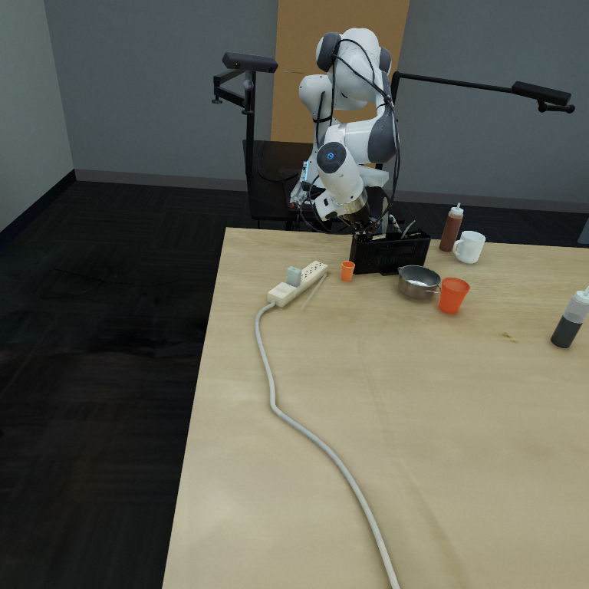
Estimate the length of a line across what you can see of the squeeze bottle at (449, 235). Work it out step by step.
Actual span ≈ 13.6 cm
Opposite edges: (445, 251), (455, 214)
Span in pixels = sqrt((455 - 445)^2 + (251 - 214)^2) = 38 px
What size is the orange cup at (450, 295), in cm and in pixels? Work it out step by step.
Actual span ≈ 10.5 cm
Opposite edges: (442, 311), (459, 278)
Span in pixels = sqrt((459 - 442)^2 + (311 - 278)^2) = 37 px
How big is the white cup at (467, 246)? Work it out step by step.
Actual span ≈ 11.3 cm
Opposite edges: (462, 261), (473, 231)
Span in pixels = sqrt((473 - 462)^2 + (261 - 231)^2) = 32 px
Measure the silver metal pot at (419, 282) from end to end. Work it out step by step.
Actual span ≈ 12.4 cm
Opposite edges: (397, 282), (440, 282)
Span in pixels = 440 - 397 = 43 px
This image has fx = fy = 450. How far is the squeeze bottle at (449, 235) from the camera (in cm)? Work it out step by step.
Depth = focal length * actual span / span in pixels = 450 * 13.6 / 38 = 161.1 cm
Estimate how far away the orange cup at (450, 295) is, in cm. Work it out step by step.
Depth = focal length * actual span / span in pixels = 450 * 10.5 / 37 = 127.7 cm
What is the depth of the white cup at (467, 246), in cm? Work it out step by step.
Depth = focal length * actual span / span in pixels = 450 * 11.3 / 32 = 158.9 cm
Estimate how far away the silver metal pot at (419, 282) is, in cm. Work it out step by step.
Depth = focal length * actual span / span in pixels = 450 * 12.4 / 43 = 129.8 cm
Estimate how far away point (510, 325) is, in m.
1.24
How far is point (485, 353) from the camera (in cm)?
111.8
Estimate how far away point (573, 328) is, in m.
1.13
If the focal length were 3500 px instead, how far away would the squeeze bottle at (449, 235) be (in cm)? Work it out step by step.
Depth = focal length * actual span / span in pixels = 3500 * 13.6 / 38 = 1252.6 cm
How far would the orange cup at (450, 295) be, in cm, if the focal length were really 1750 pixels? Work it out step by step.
Depth = focal length * actual span / span in pixels = 1750 * 10.5 / 37 = 496.6 cm
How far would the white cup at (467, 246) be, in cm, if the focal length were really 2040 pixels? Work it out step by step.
Depth = focal length * actual span / span in pixels = 2040 * 11.3 / 32 = 720.4 cm
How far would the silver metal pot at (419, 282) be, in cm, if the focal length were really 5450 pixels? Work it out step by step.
Depth = focal length * actual span / span in pixels = 5450 * 12.4 / 43 = 1571.6 cm
